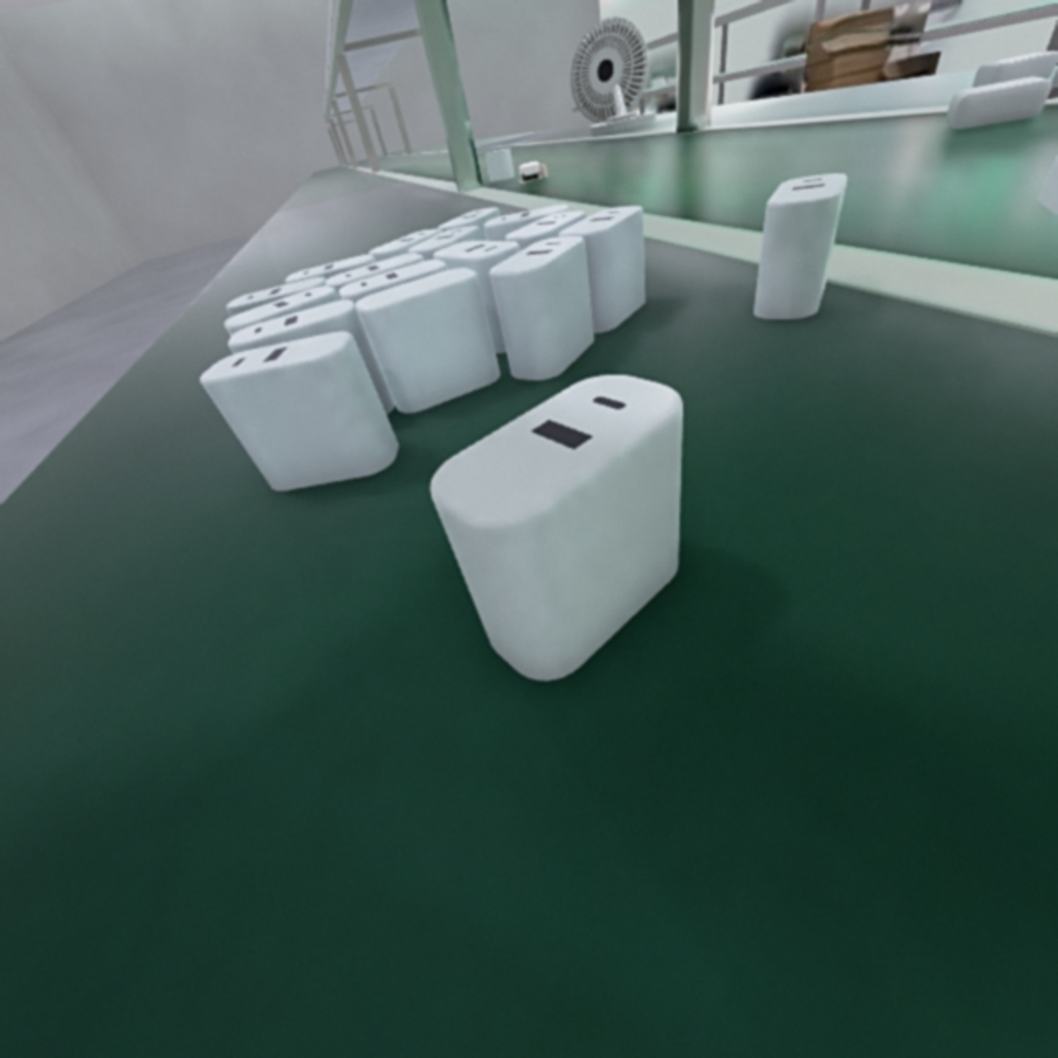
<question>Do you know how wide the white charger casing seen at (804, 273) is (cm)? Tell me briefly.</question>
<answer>roughly 2.6 cm</answer>
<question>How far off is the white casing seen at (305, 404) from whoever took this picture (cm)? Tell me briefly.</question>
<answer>The camera is 14.6 cm from the white casing seen at (305, 404).</answer>
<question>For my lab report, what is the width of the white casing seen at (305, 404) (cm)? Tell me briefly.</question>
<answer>My estimate is 4.6 cm.</answer>
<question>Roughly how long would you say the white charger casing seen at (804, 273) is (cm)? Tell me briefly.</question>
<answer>Maybe 5.6 cm.</answer>
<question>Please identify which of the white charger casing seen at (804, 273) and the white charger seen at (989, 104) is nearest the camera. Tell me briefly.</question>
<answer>The white charger casing is closest.</answer>
